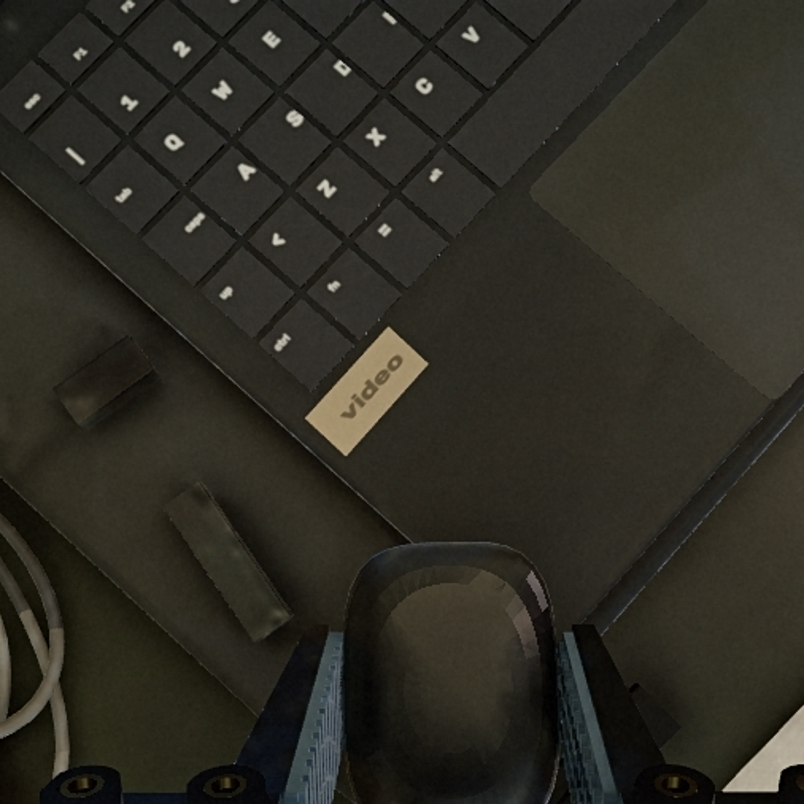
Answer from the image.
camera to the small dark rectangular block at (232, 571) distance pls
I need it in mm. 257
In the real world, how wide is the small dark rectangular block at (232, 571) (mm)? 12
